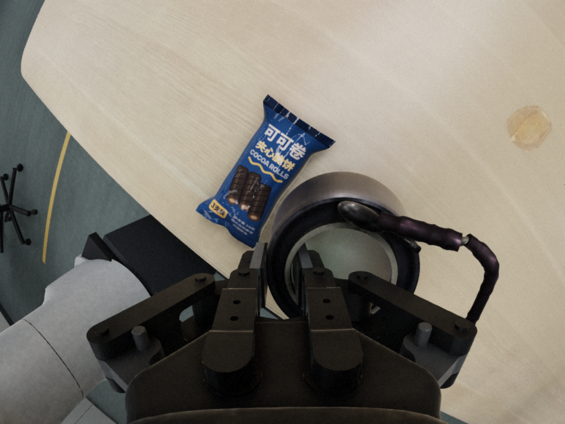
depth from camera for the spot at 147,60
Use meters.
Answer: approximately 0.232m
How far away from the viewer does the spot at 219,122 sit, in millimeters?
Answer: approximately 235mm
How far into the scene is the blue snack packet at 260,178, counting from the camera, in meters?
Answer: approximately 0.211m
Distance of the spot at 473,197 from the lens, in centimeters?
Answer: approximately 20.5cm
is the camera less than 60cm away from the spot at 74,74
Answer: yes
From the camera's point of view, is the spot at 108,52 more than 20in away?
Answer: no
